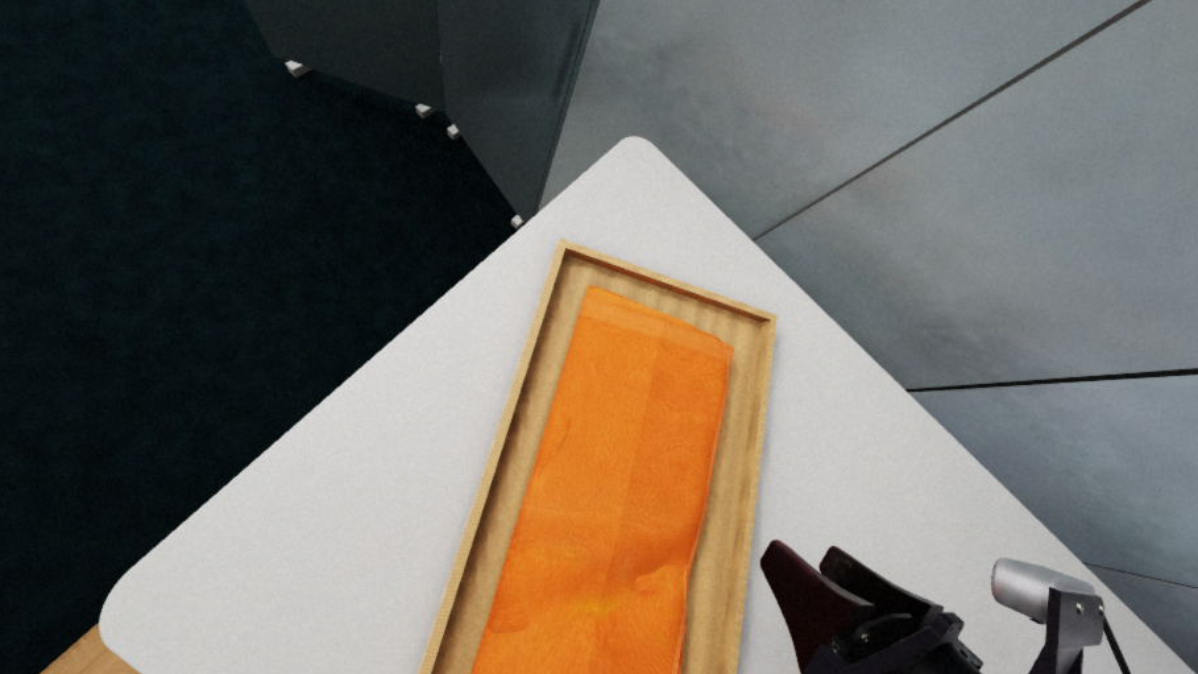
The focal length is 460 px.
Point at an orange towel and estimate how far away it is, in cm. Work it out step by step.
Location: (616, 455)
Opposite edges: (520, 507), (692, 559)
Span in the image = √((692 - 520)² + (559 - 507)²) = 180 px
Actual span ≈ 16.3 cm
Distance = focal length × actual span / span in the image = 460 × 16.3 / 180 = 41.7 cm
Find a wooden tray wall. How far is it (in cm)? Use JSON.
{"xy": [570, 249], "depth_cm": 46.7}
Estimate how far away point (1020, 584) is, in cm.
22.9
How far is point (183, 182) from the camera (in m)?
1.011
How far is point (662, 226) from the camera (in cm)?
54.2
